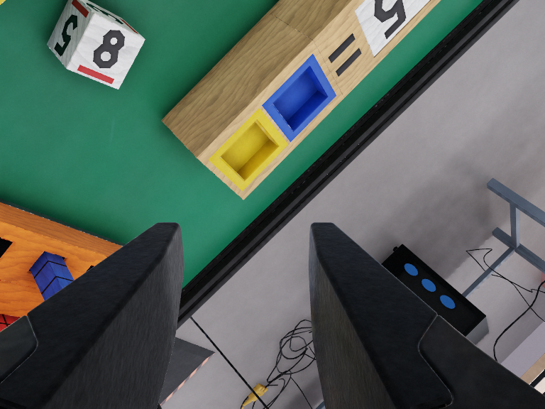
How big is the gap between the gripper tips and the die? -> 200 mm.
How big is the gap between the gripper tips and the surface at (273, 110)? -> 239 mm.
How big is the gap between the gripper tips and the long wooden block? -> 246 mm.
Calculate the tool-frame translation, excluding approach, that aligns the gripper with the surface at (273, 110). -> Right: 6 mm and down: 52 mm.
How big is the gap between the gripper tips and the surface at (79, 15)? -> 207 mm.
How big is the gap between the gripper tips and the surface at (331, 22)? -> 248 mm.
